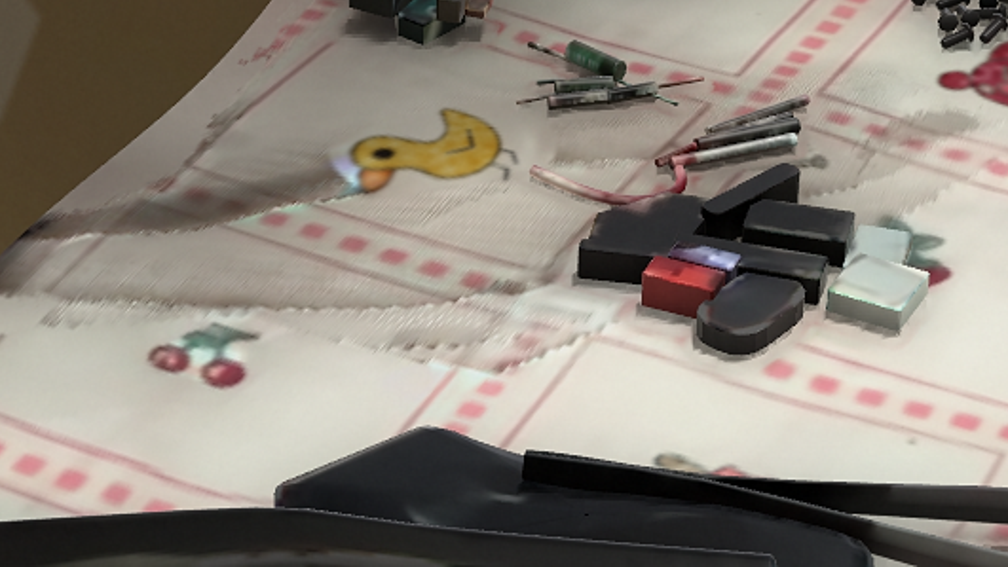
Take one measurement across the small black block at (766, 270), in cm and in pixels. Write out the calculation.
Actual size ≈ 2.5 cm
Opposite edges: (670, 251), (826, 282)
Apparent size = √((826 - 670)² + (282 - 251)²) = 159 px
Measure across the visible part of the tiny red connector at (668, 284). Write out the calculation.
Actual size ≈ 1.2 cm
Opposite edges: (641, 278), (715, 296)
Apparent size = √((715 - 641)² + (296 - 278)²) = 76 px
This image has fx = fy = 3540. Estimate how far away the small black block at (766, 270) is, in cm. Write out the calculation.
Depth = focal length · actual size / apparent size = 3540 · 2.5 / 159 = 55.7 cm
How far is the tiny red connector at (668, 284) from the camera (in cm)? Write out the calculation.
Depth = focal length · actual size / apparent size = 3540 · 1.2 / 76 = 55.9 cm
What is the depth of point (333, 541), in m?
0.480
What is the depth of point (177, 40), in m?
1.835
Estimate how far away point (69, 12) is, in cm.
184.7
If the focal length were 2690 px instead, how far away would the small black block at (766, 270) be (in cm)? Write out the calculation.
Depth = focal length · actual size / apparent size = 2690 · 2.5 / 159 = 42.3 cm
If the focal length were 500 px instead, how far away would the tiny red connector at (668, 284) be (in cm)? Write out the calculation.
Depth = focal length · actual size / apparent size = 500 · 1.2 / 76 = 7.9 cm
